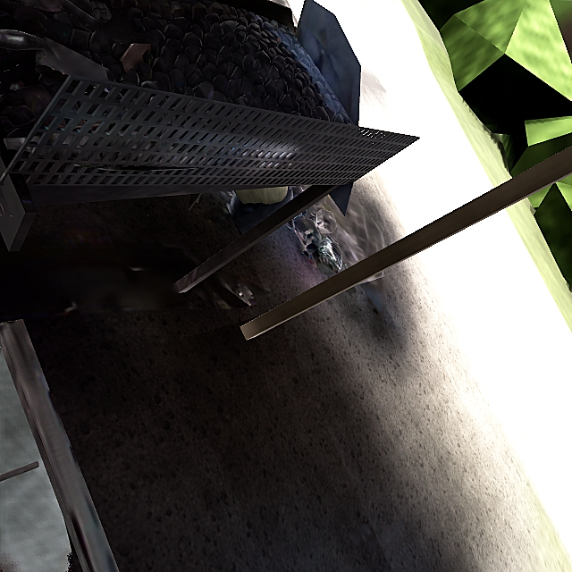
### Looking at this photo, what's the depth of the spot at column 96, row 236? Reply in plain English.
The range from the camera to the spot at column 96, row 236 is 160cm.

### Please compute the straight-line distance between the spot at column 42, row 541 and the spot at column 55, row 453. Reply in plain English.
From the spot at column 42, row 541 to the spot at column 55, row 453 it is 30cm.

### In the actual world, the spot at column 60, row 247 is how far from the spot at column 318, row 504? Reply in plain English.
Between the spot at column 60, row 247 and the spot at column 318, row 504, the distance is 130cm.

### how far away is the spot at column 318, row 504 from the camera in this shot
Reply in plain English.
The depth of the spot at column 318, row 504 is 177cm.

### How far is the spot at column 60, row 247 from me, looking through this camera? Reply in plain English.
The camera sees the spot at column 60, row 247 at a depth of 148cm.

